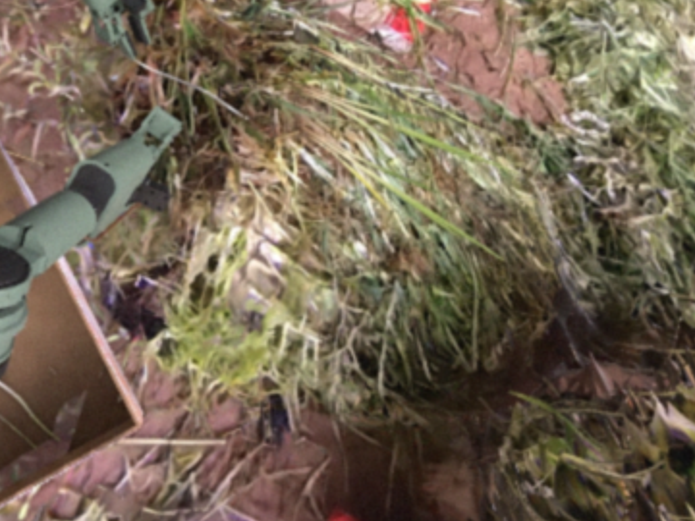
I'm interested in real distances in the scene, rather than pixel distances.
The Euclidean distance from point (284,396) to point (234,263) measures 9.9 inches.
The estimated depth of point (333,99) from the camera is 33.6 inches.
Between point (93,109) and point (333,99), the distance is 17.4 inches.
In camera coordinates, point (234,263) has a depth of 34.2 inches.
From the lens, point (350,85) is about 34.0 inches away.
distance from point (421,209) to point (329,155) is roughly 7.2 inches
